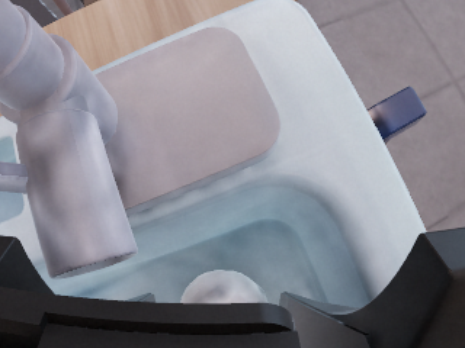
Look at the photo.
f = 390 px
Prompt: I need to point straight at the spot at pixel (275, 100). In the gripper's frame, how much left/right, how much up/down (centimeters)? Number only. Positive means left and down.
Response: (-2.0, -8.1)

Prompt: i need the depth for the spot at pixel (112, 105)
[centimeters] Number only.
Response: 13.0

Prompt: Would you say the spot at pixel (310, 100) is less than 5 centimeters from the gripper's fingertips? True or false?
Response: false

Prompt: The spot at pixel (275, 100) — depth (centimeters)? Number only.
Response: 14.1

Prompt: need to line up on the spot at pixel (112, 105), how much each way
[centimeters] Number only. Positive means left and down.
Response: (3.7, -8.3)

